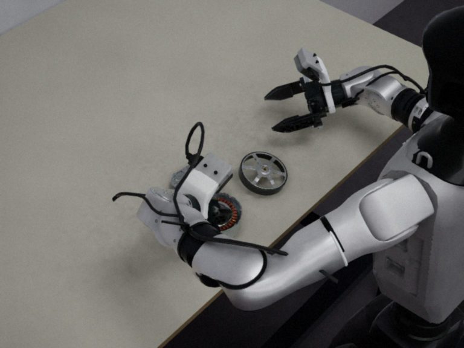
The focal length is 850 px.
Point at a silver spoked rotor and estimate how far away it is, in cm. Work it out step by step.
Pixel: (264, 170)
Opposite edges: (241, 162), (284, 184)
Apparent size = √((284 − 241)² + (184 − 162)²) = 48 px
True size ≈ 8.4 cm
Distance from the camera = focal length × true size ÷ apparent size = 850 × 8.4 ÷ 48 = 148.8 cm
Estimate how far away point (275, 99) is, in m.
1.582
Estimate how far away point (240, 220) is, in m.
1.390
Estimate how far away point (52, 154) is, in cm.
153.4
